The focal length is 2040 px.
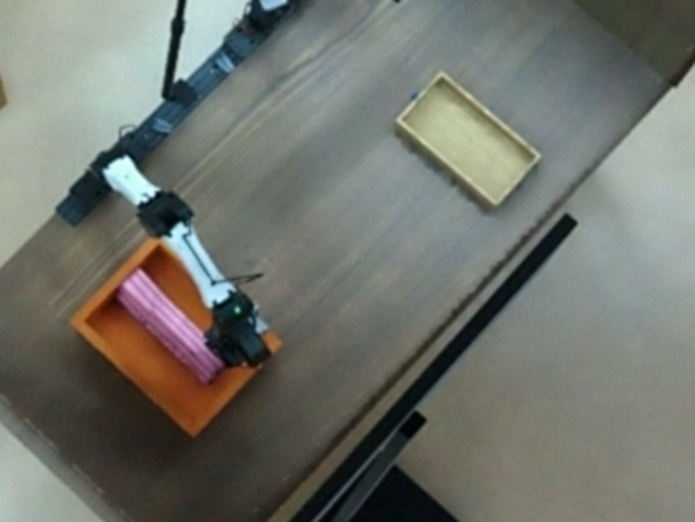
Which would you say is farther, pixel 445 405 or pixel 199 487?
pixel 445 405

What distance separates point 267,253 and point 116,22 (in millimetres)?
1181

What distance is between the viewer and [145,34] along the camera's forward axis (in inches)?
215.03

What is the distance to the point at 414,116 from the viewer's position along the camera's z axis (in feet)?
15.293

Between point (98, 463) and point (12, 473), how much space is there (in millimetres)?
807

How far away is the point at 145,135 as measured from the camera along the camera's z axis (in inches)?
180.56

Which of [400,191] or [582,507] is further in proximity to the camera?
[582,507]

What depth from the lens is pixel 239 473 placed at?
444.4cm

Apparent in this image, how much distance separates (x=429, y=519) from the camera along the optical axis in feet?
17.076

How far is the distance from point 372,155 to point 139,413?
31.12 inches

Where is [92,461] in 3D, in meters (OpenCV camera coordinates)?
(-0.556, 0.438, 4.423)

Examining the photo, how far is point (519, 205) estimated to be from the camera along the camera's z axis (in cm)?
463.8

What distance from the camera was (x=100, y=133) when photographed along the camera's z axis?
5.388 meters

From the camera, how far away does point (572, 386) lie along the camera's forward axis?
5.336 m

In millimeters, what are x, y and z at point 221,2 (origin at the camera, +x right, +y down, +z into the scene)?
(-341, -699, 5500)

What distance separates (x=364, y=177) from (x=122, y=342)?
0.665m

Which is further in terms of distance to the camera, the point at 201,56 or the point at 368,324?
the point at 201,56
